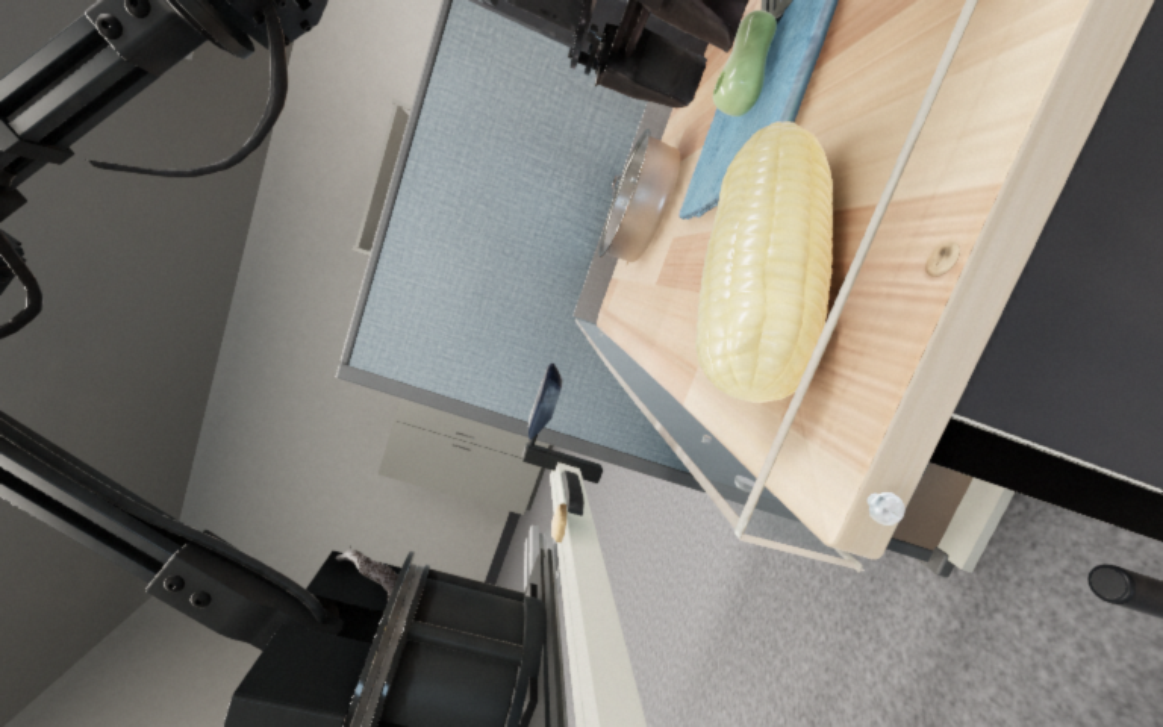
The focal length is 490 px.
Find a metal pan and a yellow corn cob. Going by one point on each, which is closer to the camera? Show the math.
Metal pan: pixel (650, 179), depth ≈ 33.5 cm
Yellow corn cob: pixel (745, 252), depth ≈ 12.1 cm
Compare the depths: 12.1 < 33.5
Answer: yellow corn cob
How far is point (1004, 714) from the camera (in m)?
0.514
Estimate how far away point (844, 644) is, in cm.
72.8
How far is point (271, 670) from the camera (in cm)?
22.0
